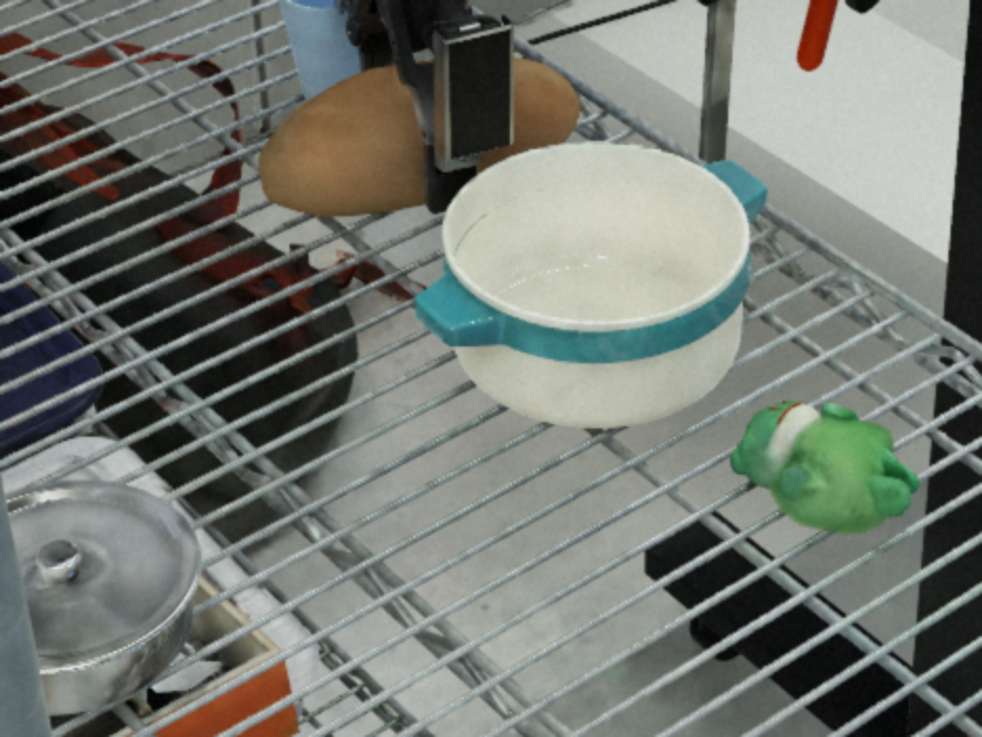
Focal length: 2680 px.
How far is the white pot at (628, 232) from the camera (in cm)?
112.3
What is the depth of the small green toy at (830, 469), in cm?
107.2
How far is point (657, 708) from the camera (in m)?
1.957
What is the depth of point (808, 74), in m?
2.617
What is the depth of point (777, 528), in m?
2.109
